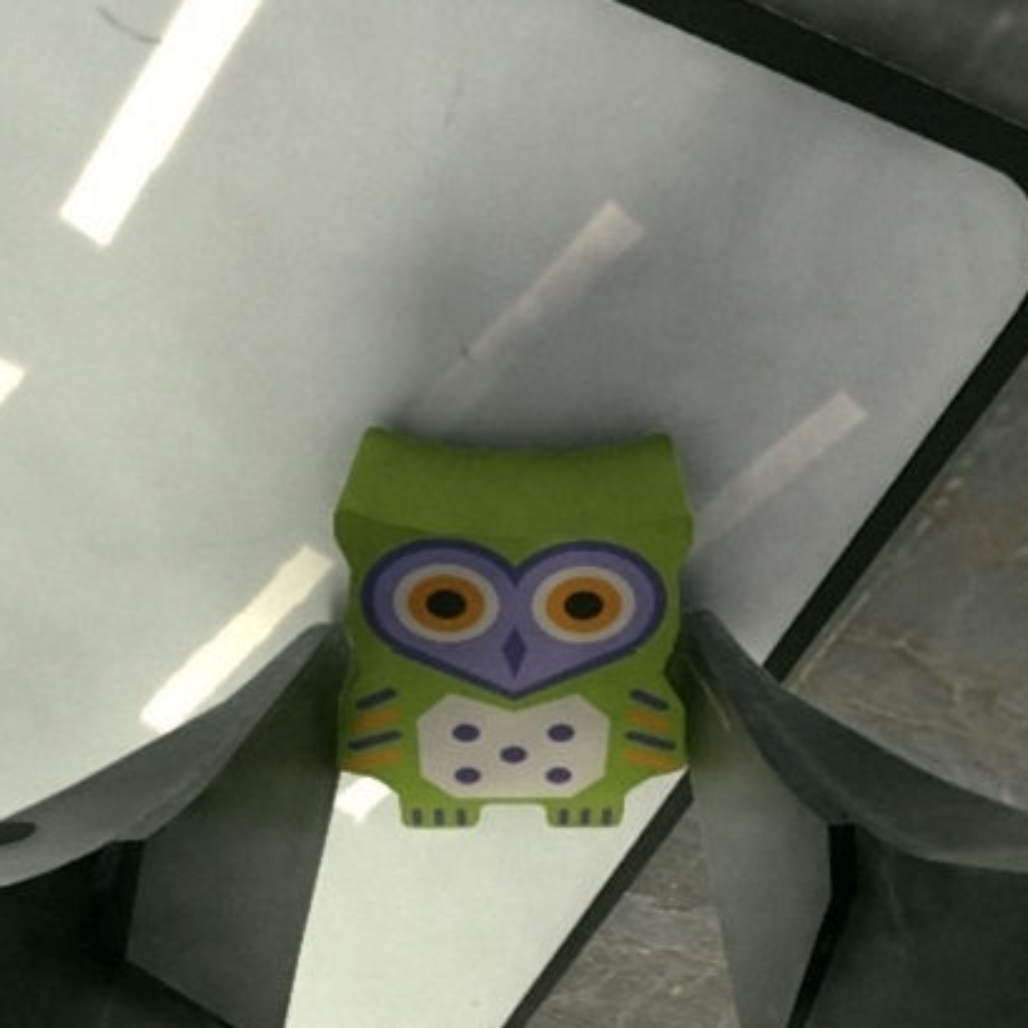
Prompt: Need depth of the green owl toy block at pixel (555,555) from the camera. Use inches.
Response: The green owl toy block at pixel (555,555) sits about 4.4 inches away.

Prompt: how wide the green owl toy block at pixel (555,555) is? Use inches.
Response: About 1.9 inches.

